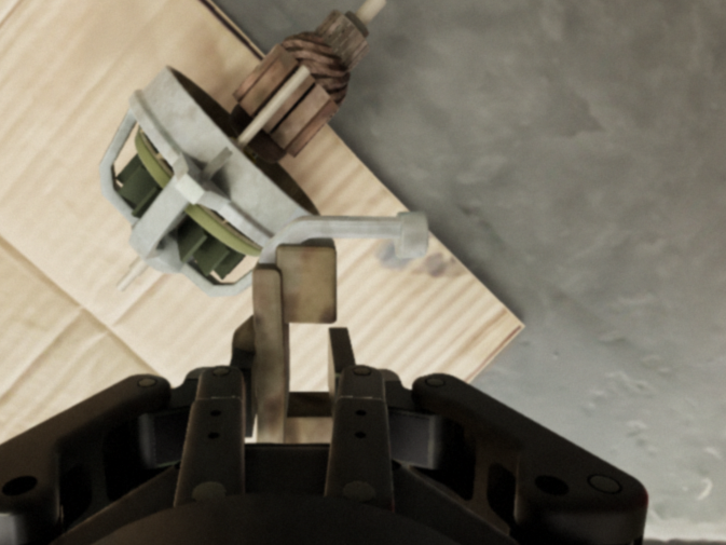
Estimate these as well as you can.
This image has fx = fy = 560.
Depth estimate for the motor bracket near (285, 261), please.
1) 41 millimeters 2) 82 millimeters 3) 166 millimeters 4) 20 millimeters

3)

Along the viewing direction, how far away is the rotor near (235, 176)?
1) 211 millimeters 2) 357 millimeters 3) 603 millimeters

1)

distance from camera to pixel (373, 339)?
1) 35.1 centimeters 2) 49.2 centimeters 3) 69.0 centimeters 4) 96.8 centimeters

1)

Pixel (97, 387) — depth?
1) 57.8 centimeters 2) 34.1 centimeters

2)

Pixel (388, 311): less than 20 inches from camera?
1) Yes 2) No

1)

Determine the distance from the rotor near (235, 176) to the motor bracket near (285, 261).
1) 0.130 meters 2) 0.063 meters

2)

